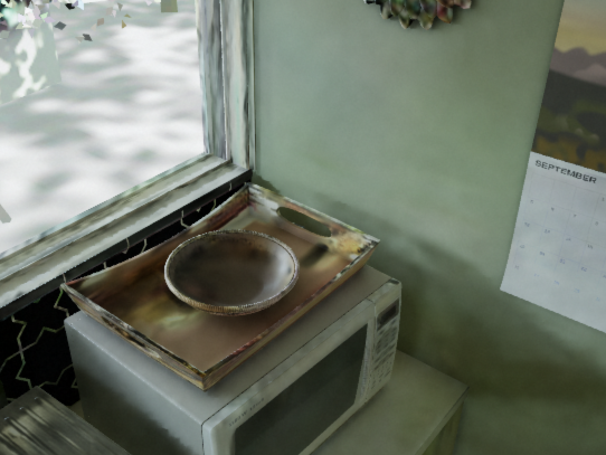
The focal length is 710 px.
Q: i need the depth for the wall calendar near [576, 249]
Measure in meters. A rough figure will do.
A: Roughly 1.3 m.
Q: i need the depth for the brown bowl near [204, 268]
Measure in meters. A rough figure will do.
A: Roughly 1.4 m.
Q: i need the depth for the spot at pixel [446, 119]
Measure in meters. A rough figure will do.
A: Roughly 1.3 m.
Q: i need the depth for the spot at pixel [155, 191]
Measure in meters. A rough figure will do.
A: Roughly 1.6 m.
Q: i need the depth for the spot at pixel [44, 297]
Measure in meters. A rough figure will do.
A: Roughly 1.4 m.
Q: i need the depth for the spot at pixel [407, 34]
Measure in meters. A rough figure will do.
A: Roughly 1.3 m.
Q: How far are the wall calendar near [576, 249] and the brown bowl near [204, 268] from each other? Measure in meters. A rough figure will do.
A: Estimated: 0.7 m.
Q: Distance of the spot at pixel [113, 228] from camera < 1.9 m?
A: Yes
